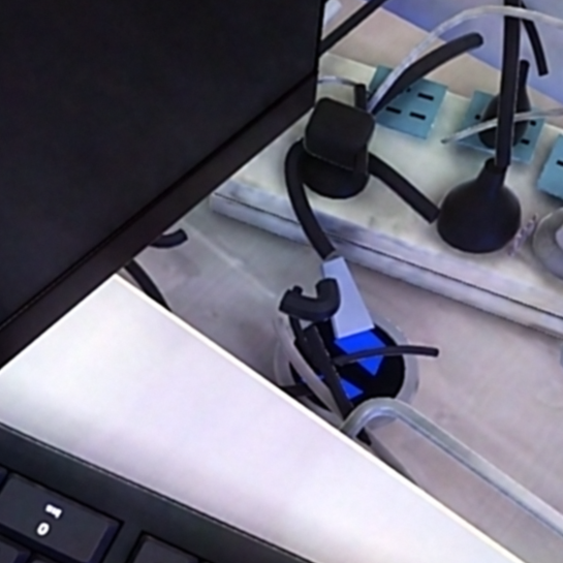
Given the spot at [214, 418] and the spot at [88, 270], the farther one from the lens is the spot at [214, 418].
Measured from the camera, the spot at [24, 356] is 36.8 cm away.
The segment joining the spot at [277, 489] and the spot at [214, 418] has a length of 3.3 cm.
As for the spot at [277, 489] and the spot at [270, 370], the farther away is the spot at [270, 370].
Relative to the camera, the spot at [111, 54] sits at a depth of 23.6 cm.
The spot at [402, 485] has a depth from the camera of 35.4 cm.
